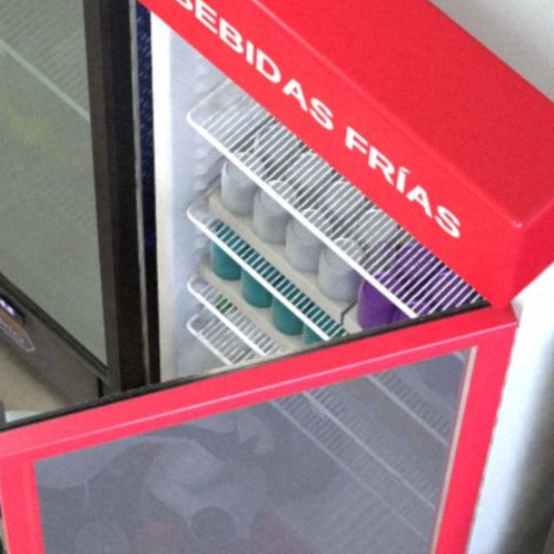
Which of the surface at 115,425 and the white wire shelf at pixel 216,350 is at the front, depth-wise?
=> The surface at 115,425 is closer to the camera.
Work out whether the surface at 9,396 or the surface at 243,387 is the more distant one.
=> Looks like the surface at 9,396.
Distance of the surface at 514,258 from the lens in m? A rough figure will do.
=> 3.3 m, roughly.
Say how far the white wire shelf at pixel 216,350 is from the surface at 9,396. [m] A rough figure will do.
=> Around 0.9 m, point to point.
camera to the surface at 125,409 distance pls
[m] A rough figure will do.
=> 3.3 m.
Depth reading at the surface at 432,79 in m? A rough figure will do.
=> 3.3 m from the camera.
Depth to the surface at 421,19, please. [m] A rough figure will do.
=> That's 3.3 m.
How far from the surface at 432,79 is the surface at 243,387 in m? A rough figure will do.
=> roughly 0.4 m
